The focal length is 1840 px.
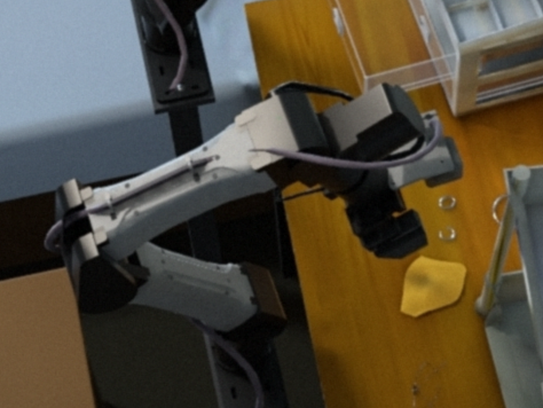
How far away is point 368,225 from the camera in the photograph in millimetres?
1912

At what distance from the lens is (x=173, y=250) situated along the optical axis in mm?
3100

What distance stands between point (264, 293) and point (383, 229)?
20.1 centimetres

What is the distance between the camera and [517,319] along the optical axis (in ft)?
7.156

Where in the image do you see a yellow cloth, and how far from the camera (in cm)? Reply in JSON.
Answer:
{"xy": [425, 288], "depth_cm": 221.4}

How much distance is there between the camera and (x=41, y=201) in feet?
9.608

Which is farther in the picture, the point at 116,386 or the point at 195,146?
the point at 116,386

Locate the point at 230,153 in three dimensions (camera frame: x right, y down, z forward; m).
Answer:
(-0.039, -0.049, 1.782)

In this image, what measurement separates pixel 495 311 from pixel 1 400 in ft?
2.421

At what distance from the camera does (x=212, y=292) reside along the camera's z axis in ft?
6.519

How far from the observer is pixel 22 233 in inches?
118.29

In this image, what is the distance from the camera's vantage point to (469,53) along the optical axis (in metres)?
2.208

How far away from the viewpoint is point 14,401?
2.506 meters

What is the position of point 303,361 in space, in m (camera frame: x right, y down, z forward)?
(0.051, 0.255, 2.991)

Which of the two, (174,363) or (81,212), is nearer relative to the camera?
(81,212)

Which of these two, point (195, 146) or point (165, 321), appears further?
point (165, 321)

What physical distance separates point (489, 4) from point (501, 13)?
0.018 m

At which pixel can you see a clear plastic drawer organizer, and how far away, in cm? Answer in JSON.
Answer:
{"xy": [411, 31], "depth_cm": 231.0}

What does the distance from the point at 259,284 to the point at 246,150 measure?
1.048 feet
